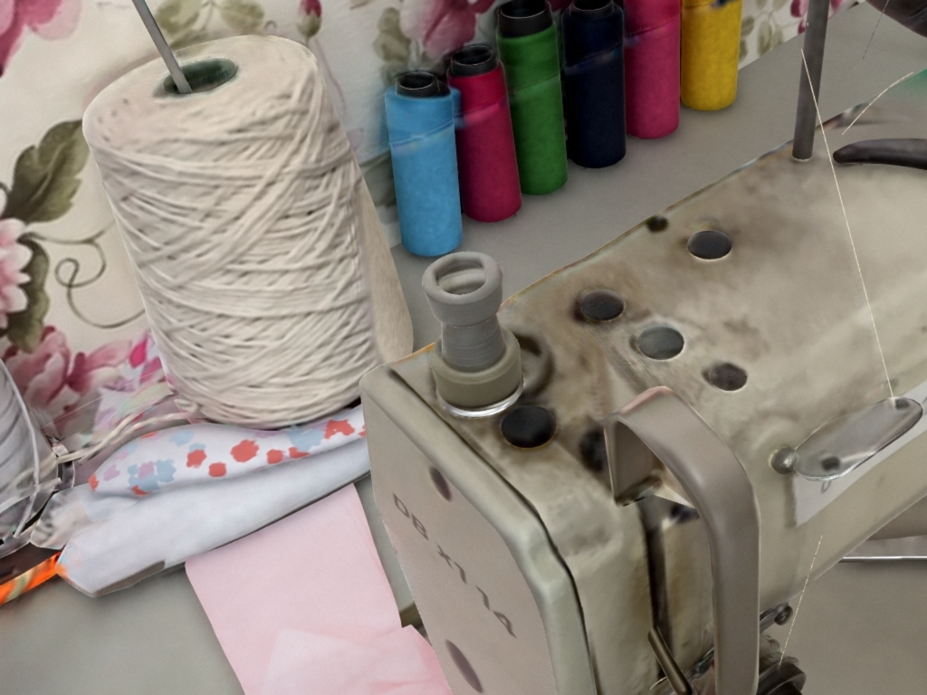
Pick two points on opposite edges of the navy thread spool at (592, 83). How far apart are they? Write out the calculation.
Actual size ≈ 3.8 cm
Endpoints: (565, 84), (624, 83)
Size in the image = √((624 − 565)² + (84 − 83)²) = 59 px
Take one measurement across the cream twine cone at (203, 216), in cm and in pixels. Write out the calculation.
Actual size ≈ 17.9 cm
Endpoints: (175, 51), (239, 426)
Size in the image = √((239 − 175)² + (426 − 51)²) = 380 px
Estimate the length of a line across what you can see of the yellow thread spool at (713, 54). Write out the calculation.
Actual size ≈ 3.8 cm
Endpoints: (681, 54), (738, 55)
Size in the image = √((738 − 681)² + (55 − 54)²) = 57 px
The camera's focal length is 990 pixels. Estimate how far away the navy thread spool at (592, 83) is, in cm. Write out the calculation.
Distance from the camera = focal length × actual size ÷ size in the image = 990 × 3.8 ÷ 59 = 63.8 cm
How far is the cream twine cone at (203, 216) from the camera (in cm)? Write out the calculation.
Distance from the camera = focal length × actual size ÷ size in the image = 990 × 17.9 ÷ 380 = 46.6 cm
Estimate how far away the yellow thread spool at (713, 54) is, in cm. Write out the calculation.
Distance from the camera = focal length × actual size ÷ size in the image = 990 × 3.8 ÷ 57 = 66.0 cm
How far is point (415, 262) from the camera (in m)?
0.616
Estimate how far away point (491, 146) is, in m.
0.598
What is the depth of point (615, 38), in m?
0.606
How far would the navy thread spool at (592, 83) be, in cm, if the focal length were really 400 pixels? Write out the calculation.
Distance from the camera = focal length × actual size ÷ size in the image = 400 × 3.8 ÷ 59 = 25.8 cm
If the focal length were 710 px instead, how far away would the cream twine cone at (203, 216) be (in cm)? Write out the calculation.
Distance from the camera = focal length × actual size ÷ size in the image = 710 × 17.9 ÷ 380 = 33.4 cm
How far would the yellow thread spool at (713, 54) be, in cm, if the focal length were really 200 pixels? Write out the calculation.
Distance from the camera = focal length × actual size ÷ size in the image = 200 × 3.8 ÷ 57 = 13.3 cm
